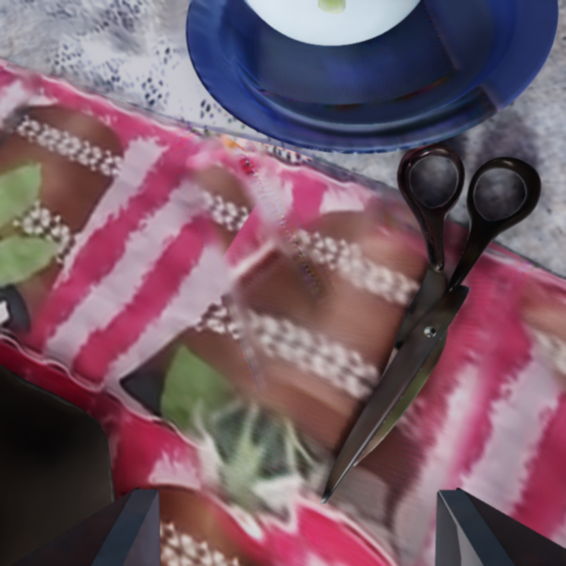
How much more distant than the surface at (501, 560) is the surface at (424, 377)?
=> Around 139 millimeters
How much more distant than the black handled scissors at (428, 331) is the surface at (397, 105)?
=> Around 57 millimeters
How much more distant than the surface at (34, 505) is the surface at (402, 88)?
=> Around 80 millimeters
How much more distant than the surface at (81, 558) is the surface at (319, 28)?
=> Around 186 millimeters
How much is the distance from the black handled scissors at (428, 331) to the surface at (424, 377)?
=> Around 21 millimeters
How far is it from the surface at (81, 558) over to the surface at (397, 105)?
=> Around 269 millimeters
